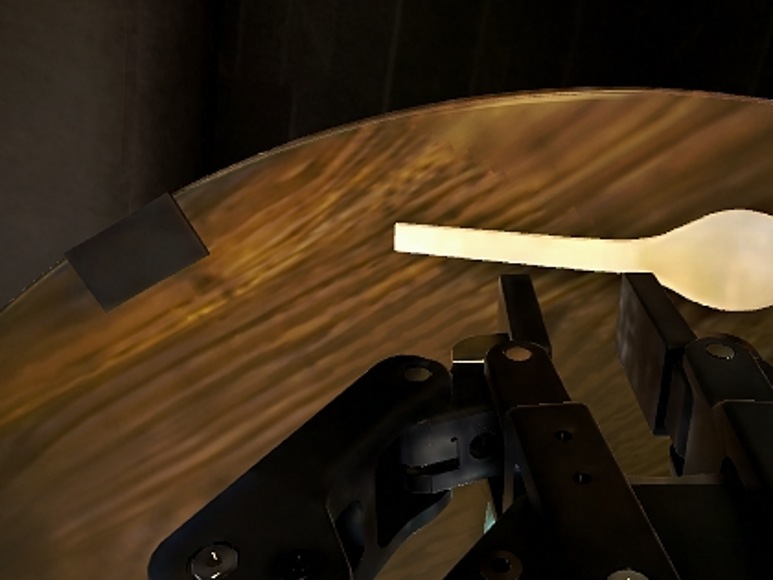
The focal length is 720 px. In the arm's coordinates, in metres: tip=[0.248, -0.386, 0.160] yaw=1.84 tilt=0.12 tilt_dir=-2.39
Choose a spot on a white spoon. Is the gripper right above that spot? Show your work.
White spoon: at (737, 240)
Going straight down, the gripper lands at: (539, 220)
Gap right in the image: about 0.072 m
Gap up in the image: about -0.006 m
Image right, in the arm's axes = (cos(yaw), sin(yaw)) = (cos(1.84), sin(1.84)) = (-0.266, 0.964)
Image up, in the arm's axes = (-sin(yaw), cos(yaw)) = (-0.964, -0.266)
Move = gap right * image right + gap up * image up = 0.072 * (-0.266, 0.964) + (-0.006) * (-0.964, -0.266) = (-0.013, 0.071) m
Goal = tip + move = (0.248, -0.386) + (-0.013, 0.071) = (0.235, -0.315) m
Length of the move = sqrt((-0.013)^2 + 0.071^2) = 0.072 m
Lined up (within 0.02 m)? 0.072 >= 0.02, so no
